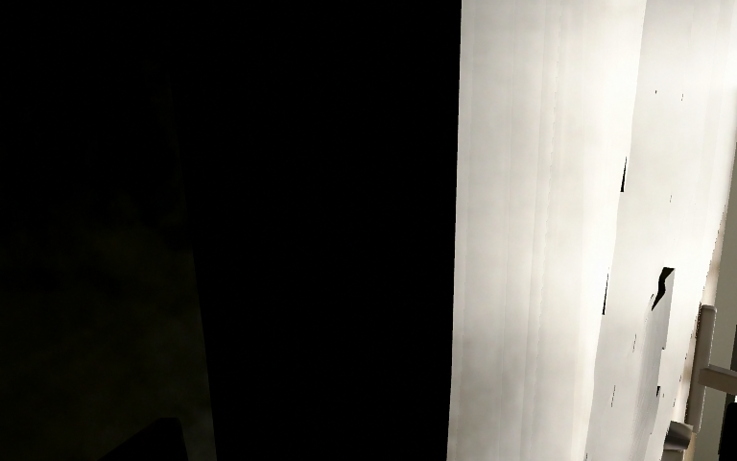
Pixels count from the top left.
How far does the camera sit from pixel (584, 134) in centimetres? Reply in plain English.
Pixel (584, 134) sits about 11.7 cm away.

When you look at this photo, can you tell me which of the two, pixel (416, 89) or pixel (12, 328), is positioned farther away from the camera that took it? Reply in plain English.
Pixel (12, 328) sits farther back.

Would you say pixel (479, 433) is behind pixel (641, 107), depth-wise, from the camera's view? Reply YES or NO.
NO

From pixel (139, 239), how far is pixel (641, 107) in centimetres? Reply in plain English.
Close to 57.5 cm.

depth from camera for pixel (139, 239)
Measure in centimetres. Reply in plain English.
About 13.2 cm.

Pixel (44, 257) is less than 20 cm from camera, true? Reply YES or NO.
YES

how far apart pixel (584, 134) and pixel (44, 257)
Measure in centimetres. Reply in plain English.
It comes to 7.4 cm.

